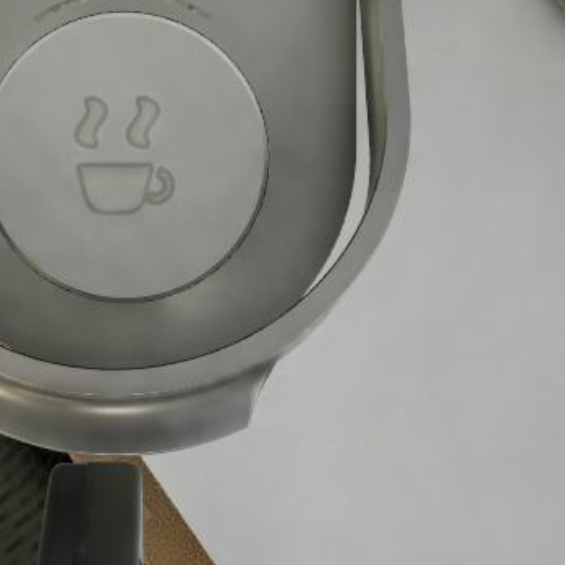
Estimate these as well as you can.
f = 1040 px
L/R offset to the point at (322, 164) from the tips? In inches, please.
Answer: right: 1.7 inches
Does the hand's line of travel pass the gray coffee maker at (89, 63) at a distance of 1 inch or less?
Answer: no
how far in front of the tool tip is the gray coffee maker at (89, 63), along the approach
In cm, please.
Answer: roughly 9.6 centimeters
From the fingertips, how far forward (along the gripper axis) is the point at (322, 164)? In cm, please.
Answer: roughly 9.1 centimeters
